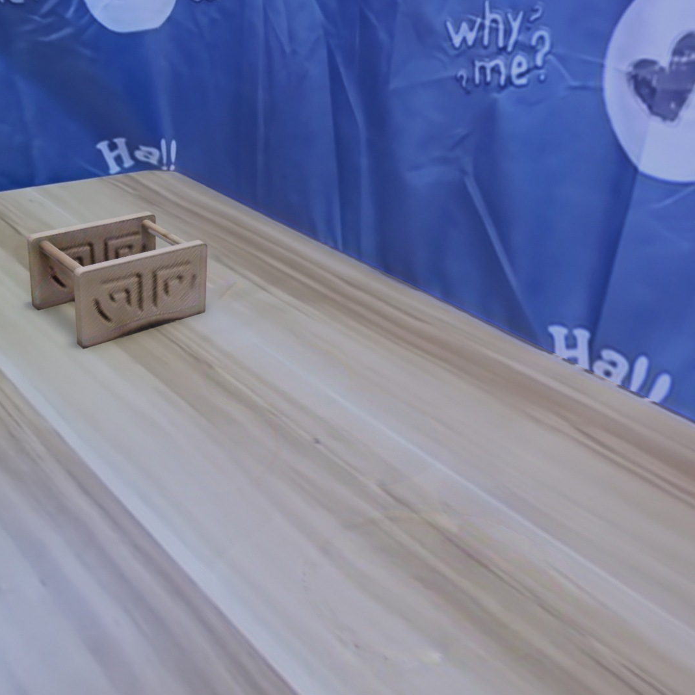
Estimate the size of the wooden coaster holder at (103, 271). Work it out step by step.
Real size ≈ 13.7 cm
Edge pixels: (31, 296), (206, 261)
Apparent size = √((206 − 31)² + (296 − 261)²) = 178 px
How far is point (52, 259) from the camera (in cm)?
59.6
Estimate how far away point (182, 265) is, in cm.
58.9
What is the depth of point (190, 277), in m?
0.599
